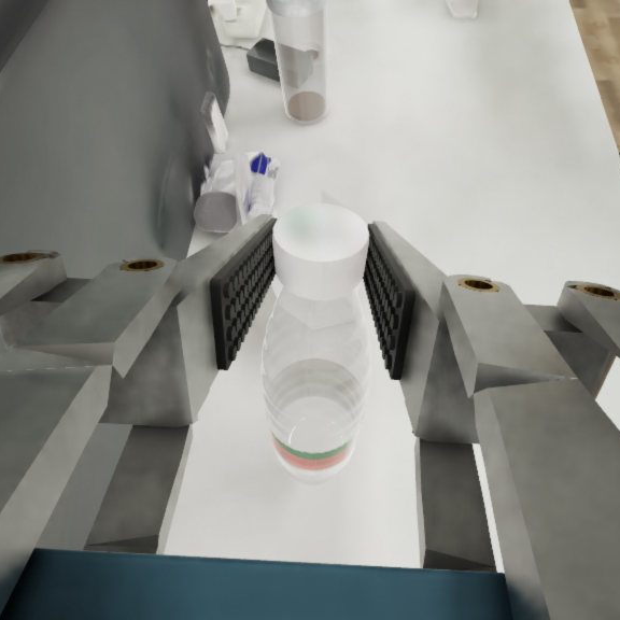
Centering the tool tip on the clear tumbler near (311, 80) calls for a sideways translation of 2.5 centimetres to the left.
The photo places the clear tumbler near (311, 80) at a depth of 46.8 centimetres.
